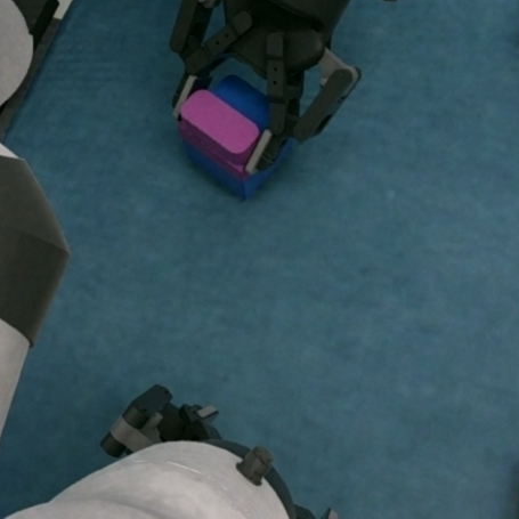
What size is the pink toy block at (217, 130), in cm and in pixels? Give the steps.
True span ≈ 6.0 cm
Opposite edges: (182, 104), (249, 154)
Span in pixels = √((249 − 182)² + (154 − 104)²) = 84 px
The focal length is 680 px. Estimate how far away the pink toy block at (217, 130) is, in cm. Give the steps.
Distance from the camera = focal length × true span ÷ span in pixels = 680 × 6.0 ÷ 84 = 48.6 cm
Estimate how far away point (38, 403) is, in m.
0.486
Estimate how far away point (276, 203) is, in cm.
54.9
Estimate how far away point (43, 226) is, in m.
0.182
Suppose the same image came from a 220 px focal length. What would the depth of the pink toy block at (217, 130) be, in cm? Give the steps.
Distance from the camera = focal length × true span ÷ span in pixels = 220 × 6.0 ÷ 84 = 15.7 cm
